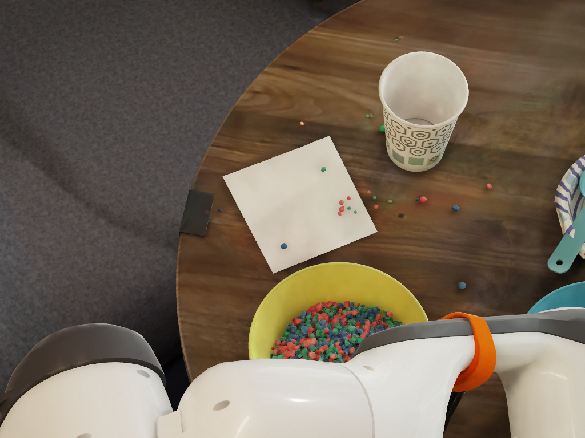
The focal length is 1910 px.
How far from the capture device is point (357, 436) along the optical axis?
1.265 m

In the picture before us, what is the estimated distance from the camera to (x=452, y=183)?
197.5 cm

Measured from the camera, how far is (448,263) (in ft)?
6.336

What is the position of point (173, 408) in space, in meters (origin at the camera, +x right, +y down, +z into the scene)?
(-0.185, 0.296, 2.977)

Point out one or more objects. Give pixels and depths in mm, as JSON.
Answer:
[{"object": "paper cup", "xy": [417, 84], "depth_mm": 1952}, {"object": "white napkin", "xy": [290, 213], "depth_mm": 1952}, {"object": "teal measuring scoop", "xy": [569, 244], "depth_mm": 1898}]

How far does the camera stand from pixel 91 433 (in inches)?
49.02

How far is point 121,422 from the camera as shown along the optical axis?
1.252 m

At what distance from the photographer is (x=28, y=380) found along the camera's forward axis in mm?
1285

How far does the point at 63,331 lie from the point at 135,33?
158.1 centimetres

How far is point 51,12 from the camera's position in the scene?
9.364 feet

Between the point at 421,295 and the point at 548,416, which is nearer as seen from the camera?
the point at 548,416

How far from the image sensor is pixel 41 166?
2.732 metres

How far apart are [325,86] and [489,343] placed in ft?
2.218

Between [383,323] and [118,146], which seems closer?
[383,323]

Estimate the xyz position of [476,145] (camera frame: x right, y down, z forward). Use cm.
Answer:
(19.3, -7.7, 199.7)

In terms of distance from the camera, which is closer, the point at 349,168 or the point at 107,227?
the point at 349,168

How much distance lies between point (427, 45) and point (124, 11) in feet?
2.974

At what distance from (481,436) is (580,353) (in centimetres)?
40.5
